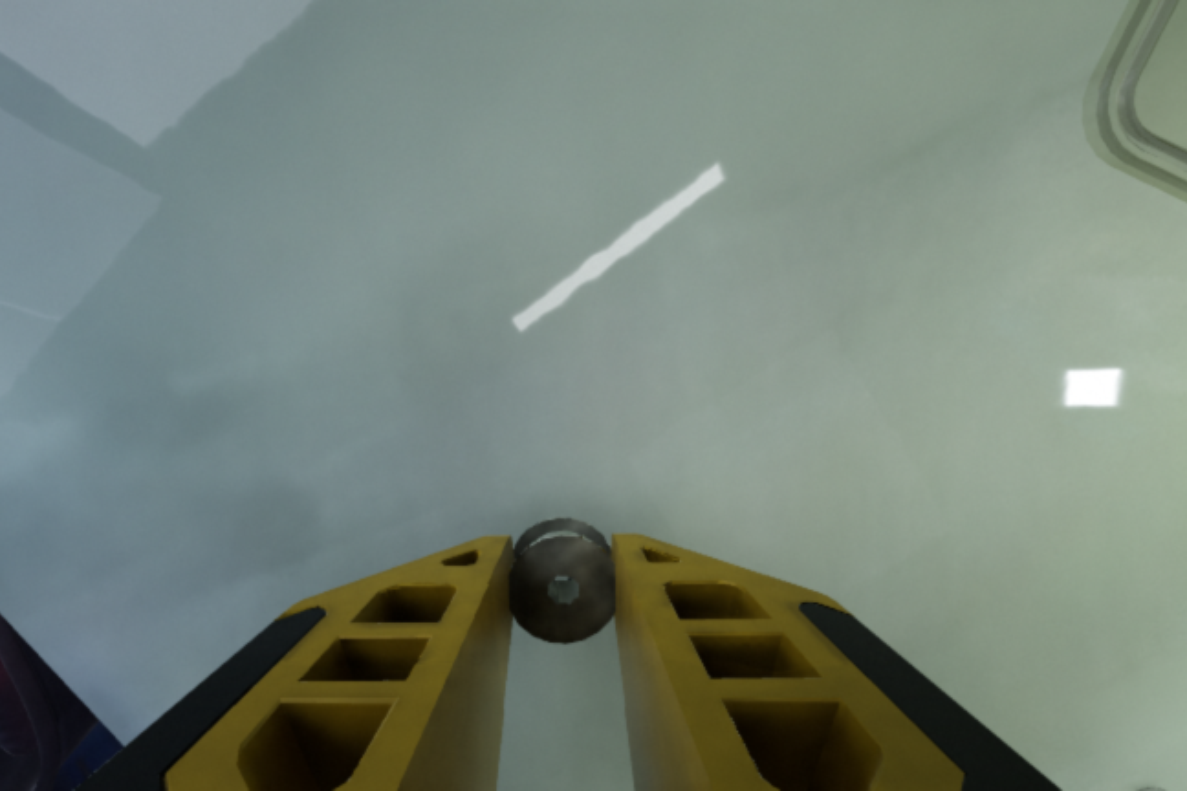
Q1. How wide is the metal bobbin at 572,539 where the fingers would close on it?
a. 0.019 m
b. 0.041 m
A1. a. 0.019 m

